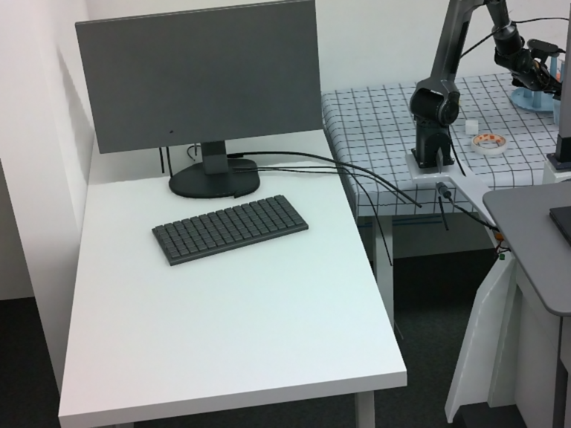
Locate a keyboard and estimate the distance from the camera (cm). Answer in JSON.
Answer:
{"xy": [267, 216], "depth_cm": 201.2}

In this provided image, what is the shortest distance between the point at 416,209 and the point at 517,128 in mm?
410

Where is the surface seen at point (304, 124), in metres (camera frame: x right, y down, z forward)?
(0.042, -0.197, 2.114)

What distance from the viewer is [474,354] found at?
2239 mm

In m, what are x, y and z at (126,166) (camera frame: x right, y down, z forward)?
(-0.381, -0.114, 2.292)

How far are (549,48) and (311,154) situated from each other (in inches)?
24.87

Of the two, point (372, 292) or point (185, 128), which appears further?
point (185, 128)

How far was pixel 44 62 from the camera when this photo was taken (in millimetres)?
1842

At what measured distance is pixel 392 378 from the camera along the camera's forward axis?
159.1 cm

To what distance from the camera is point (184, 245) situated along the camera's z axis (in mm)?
1936

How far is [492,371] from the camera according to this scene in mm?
2270

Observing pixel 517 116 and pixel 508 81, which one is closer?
pixel 517 116

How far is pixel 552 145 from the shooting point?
244.7 centimetres

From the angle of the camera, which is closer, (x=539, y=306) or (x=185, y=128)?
(x=539, y=306)

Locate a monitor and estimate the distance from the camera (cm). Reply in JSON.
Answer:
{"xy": [265, 64], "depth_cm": 203.5}

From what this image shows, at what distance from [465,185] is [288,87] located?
451mm

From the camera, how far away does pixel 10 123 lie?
73.80 inches

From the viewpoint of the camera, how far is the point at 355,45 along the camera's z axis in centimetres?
277.9

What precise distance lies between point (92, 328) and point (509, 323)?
0.953 metres
